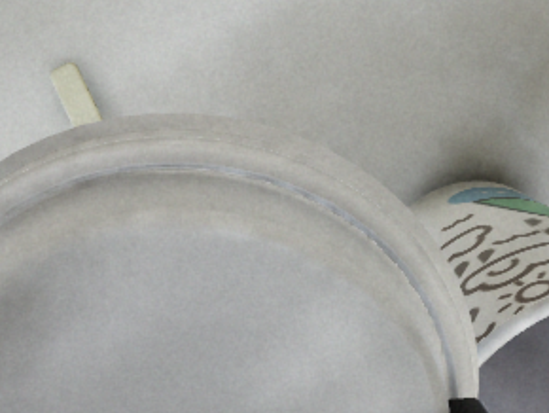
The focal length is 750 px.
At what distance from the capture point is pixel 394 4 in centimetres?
24.9

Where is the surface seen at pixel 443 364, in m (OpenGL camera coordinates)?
(0.024, -0.023, -0.110)

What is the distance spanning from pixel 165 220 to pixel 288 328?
2.1 centimetres

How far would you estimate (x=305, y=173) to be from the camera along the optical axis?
0.10 meters

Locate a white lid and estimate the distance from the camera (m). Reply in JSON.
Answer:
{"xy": [254, 370], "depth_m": 0.096}

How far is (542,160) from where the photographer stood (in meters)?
0.27

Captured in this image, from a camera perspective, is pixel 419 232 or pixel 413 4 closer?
pixel 419 232

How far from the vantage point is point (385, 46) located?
253 millimetres

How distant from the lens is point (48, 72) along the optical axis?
246 millimetres

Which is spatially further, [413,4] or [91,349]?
[413,4]

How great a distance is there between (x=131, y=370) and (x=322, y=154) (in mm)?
39

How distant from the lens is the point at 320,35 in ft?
0.82

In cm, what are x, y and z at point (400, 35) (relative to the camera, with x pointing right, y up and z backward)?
(3.9, 5.4, -25.2)

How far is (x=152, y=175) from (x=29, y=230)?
1.7cm

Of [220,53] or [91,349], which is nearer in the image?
[91,349]

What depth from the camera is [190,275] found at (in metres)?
0.09

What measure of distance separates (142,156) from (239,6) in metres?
0.16

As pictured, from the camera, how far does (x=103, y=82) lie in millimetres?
248
